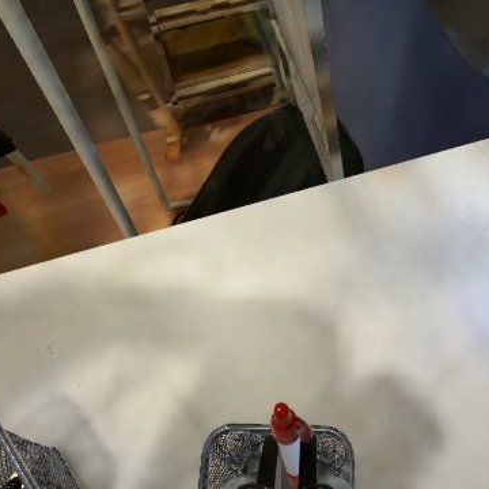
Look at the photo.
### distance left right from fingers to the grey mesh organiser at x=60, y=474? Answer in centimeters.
18.9 centimeters to the left.

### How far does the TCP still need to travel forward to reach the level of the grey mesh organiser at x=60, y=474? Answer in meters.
0.154 meters.

